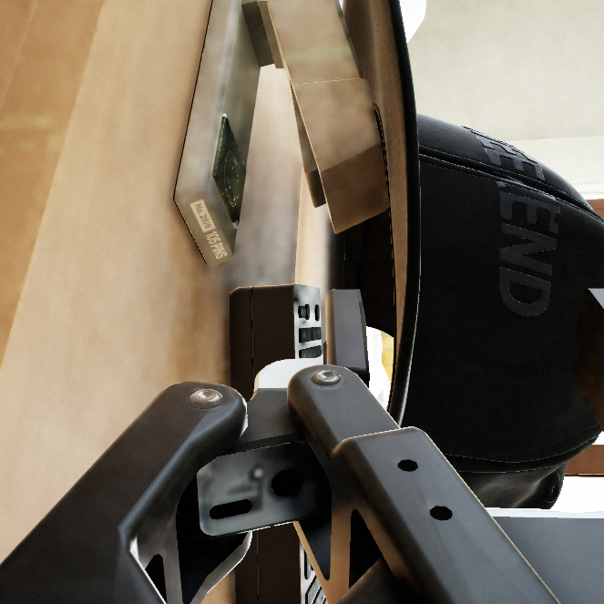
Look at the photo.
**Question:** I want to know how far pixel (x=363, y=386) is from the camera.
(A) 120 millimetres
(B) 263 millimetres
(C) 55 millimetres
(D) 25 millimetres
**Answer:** A

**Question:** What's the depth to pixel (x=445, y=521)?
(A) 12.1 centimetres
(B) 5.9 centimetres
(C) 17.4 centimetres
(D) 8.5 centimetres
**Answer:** D

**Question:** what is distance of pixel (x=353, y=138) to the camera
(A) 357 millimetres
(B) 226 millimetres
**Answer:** B

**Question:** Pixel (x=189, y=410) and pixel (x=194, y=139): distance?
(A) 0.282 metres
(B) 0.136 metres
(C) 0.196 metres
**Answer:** B

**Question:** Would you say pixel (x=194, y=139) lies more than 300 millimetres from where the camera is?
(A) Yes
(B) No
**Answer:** B

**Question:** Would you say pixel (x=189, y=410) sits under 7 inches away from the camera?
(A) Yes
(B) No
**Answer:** A

